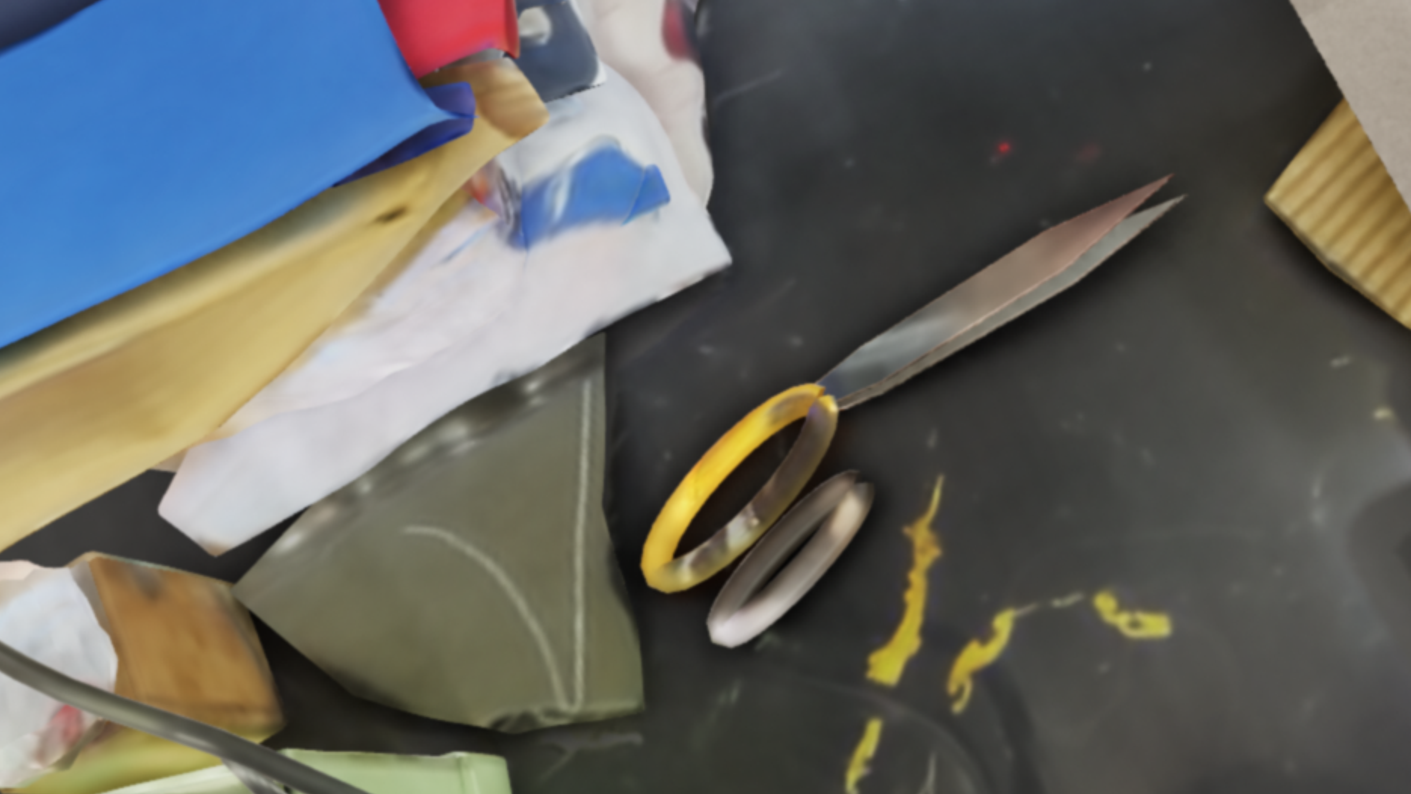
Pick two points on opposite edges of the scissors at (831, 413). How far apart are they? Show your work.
Physical size ~ 15.4 cm
Endpoints: (641, 566), (1080, 214)
Size in pixels = sqrt((1080 - 641)**2 + (566 - 214)**2) = 563 px
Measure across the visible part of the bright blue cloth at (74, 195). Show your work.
Physical size ~ 6.7 cm
Endpoints: (6, 46), (120, 294)
Size in pixels = sqrt((120 - 6)**2 + (294 - 46)**2) = 273 px
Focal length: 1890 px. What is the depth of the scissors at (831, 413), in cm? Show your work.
Depth = focal length * physical size / size in pixels = 1890 * 15.4 / 563 = 51.7 cm
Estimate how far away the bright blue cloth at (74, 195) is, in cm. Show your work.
Depth = focal length * physical size / size in pixels = 1890 * 6.7 / 273 = 46.4 cm
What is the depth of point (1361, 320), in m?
0.490
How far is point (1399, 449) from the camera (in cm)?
47.8
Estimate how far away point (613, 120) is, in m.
0.516
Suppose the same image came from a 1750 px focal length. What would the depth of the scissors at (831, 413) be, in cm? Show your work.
Depth = focal length * physical size / size in pixels = 1750 * 15.4 / 563 = 47.9 cm
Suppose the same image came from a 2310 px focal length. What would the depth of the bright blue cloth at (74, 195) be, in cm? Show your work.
Depth = focal length * physical size / size in pixels = 2310 * 6.7 / 273 = 56.7 cm
